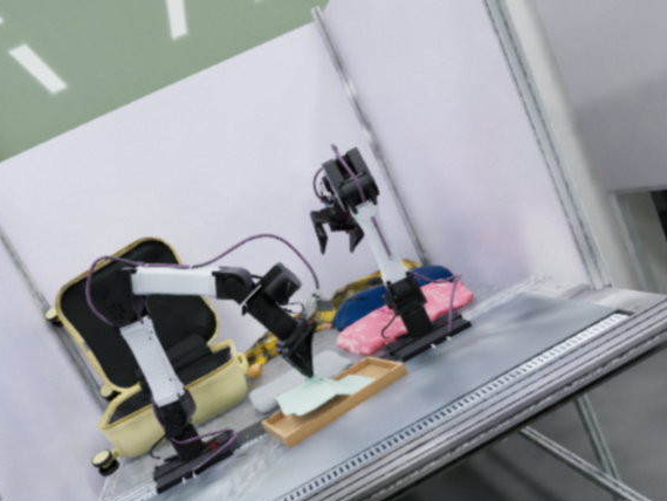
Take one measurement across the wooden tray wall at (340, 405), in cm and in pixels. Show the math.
Actual size ≈ 29.0 cm
Edges: (289, 438), (404, 366)
Apparent size = √((404 − 289)² + (438 − 366)²) = 136 px
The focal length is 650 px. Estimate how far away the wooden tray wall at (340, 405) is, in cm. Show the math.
Distance from the camera = focal length × actual size / apparent size = 650 × 29.0 / 136 = 138.6 cm
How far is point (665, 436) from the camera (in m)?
2.122
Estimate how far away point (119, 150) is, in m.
2.118
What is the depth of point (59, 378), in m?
1.941
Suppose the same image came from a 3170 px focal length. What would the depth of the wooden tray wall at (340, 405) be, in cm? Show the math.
Distance from the camera = focal length × actual size / apparent size = 3170 × 29.0 / 136 = 676.0 cm
